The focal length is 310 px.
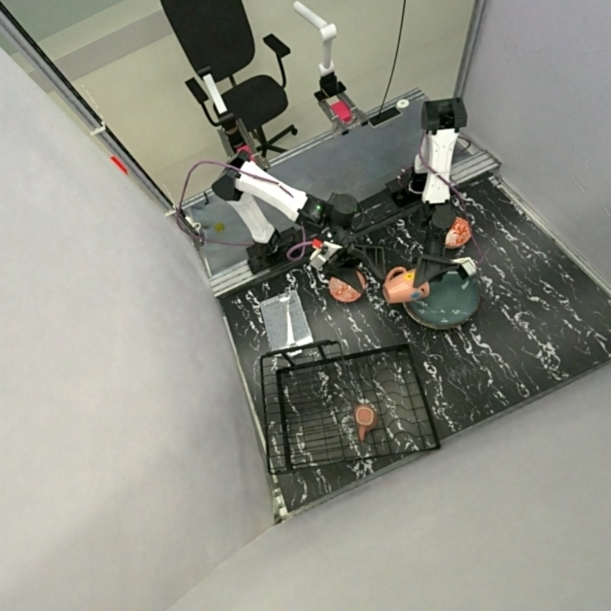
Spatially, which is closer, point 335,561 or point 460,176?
point 335,561

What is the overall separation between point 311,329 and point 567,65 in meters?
1.005

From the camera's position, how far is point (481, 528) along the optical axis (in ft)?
0.663

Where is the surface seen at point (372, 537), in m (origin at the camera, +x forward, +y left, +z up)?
(0.290, -0.064, -0.221)

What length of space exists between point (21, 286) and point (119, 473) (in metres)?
0.238

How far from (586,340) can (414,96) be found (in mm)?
1229

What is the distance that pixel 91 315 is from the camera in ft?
1.316

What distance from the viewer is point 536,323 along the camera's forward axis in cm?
89.9

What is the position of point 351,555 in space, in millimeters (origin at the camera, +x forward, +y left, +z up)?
(270, -40, -221)

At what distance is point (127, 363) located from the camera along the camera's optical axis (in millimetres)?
441

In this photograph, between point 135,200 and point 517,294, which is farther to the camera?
point 517,294

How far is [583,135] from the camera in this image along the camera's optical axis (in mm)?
847

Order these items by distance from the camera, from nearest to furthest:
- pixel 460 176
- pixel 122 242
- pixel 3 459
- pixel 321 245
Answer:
pixel 3 459
pixel 122 242
pixel 321 245
pixel 460 176

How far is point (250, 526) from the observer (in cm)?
69.7

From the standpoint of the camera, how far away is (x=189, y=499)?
1.623 feet

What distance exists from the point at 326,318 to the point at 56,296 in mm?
774

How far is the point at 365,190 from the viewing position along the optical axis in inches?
48.21
